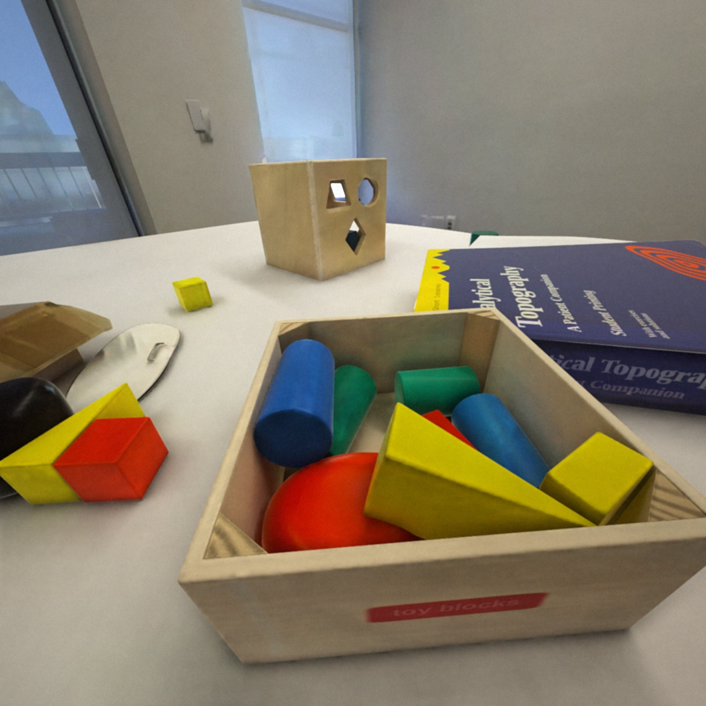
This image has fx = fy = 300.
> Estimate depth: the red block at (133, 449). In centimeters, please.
14.6 cm
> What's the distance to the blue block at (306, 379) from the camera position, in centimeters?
12.4 cm
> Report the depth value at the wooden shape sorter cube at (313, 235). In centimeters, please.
38.9 cm
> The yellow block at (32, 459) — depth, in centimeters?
13.7 cm
